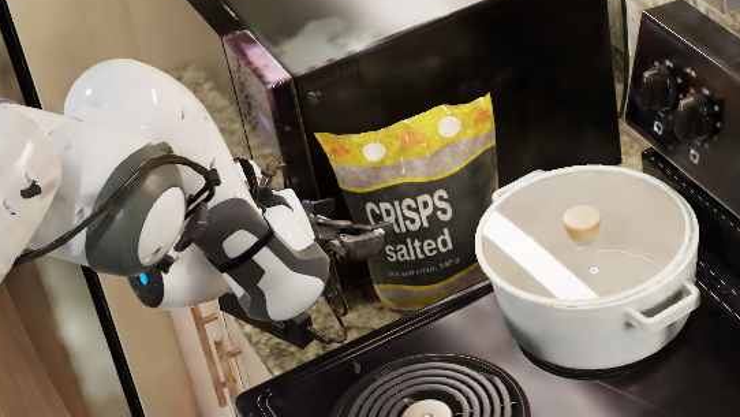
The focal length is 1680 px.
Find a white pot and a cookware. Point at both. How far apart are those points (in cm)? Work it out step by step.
White pot: at (568, 327), depth ≈ 183.5 cm
Cookware: at (546, 261), depth ≈ 187.6 cm
Offset across the image ≈ 7.2 cm
Depth offset = 187.6 - 183.5 = 4.1 cm
Straight-line distance = √(offset across the image² + depth offset²) = √(7.2² + 4.1²) = 8.3 cm
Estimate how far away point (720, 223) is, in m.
1.97
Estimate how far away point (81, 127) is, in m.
1.35
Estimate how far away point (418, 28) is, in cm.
201.3
